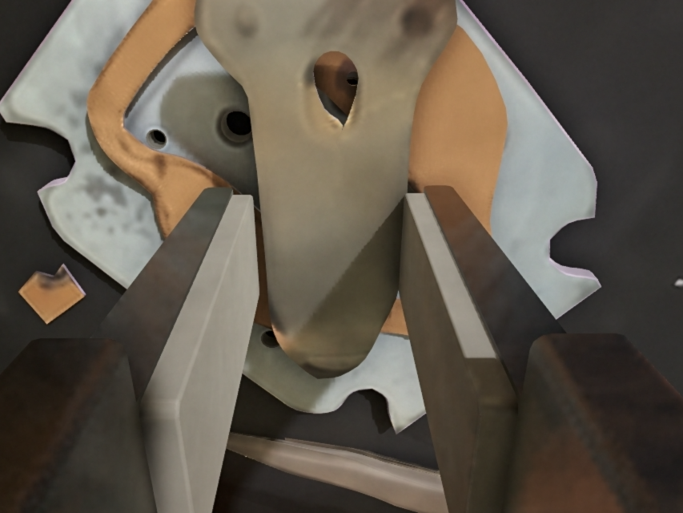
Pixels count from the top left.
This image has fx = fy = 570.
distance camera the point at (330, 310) The point at (330, 310) appears at a camera distance of 9.5 cm.
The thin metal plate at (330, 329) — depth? The thin metal plate at (330, 329) has a depth from the camera of 9.7 cm.
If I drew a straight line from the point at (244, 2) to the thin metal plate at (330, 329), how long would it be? Taking depth into account, the point at (244, 2) and the thin metal plate at (330, 329) are 5.2 cm apart.
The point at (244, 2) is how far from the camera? The point at (244, 2) has a depth from the camera of 7.2 cm.
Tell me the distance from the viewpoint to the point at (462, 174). The point at (462, 174) appears at a camera distance of 9.6 cm.
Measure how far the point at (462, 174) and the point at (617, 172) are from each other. The point at (617, 172) lies at a distance from the point at (462, 174) of about 3.2 cm.
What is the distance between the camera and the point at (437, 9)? The camera sees the point at (437, 9) at a depth of 7.3 cm.
